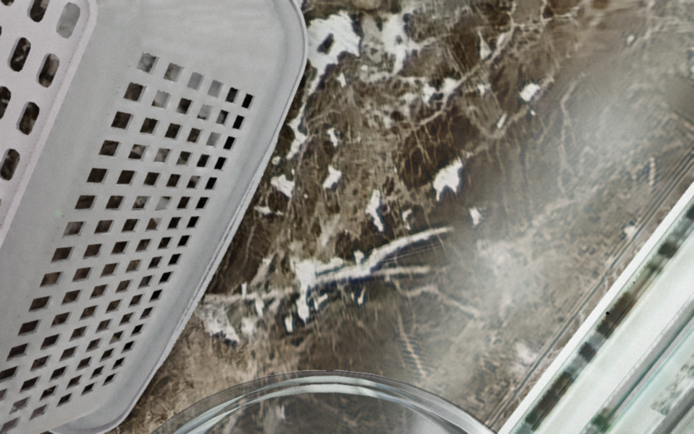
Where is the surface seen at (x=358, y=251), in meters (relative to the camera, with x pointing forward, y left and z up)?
(0.268, -0.006, -0.017)

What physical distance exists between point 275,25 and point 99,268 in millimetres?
129

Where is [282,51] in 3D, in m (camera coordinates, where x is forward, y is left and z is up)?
(0.248, 0.030, 0.077)

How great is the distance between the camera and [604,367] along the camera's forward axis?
0.271m

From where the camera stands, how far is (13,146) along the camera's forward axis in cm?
16.2

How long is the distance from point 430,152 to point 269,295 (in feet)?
0.355

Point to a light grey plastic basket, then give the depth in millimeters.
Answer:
[106,68], 159 millimeters

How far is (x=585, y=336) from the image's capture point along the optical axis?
0.913ft

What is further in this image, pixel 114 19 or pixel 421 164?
pixel 421 164

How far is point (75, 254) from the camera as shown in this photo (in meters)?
0.191

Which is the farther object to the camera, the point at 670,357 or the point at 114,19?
the point at 670,357

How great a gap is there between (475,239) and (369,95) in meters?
0.087

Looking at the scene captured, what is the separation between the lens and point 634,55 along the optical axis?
0.244 metres

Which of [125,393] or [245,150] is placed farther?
[125,393]

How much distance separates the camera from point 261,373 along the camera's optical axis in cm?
28.2

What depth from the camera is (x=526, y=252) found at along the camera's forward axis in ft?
0.860

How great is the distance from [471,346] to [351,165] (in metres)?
0.110

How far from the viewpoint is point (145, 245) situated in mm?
274
